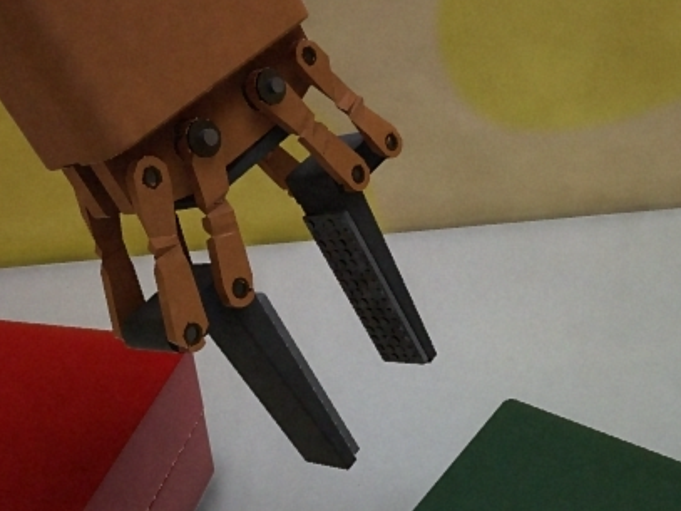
true distance the surface at [449, 488] to the surface at [432, 228]: 31.9 cm
the surface at [295, 86] or the surface at [243, 480] farther away: the surface at [243, 480]
range the surface at [405, 118] to the surface at [186, 201]: 33.3 cm
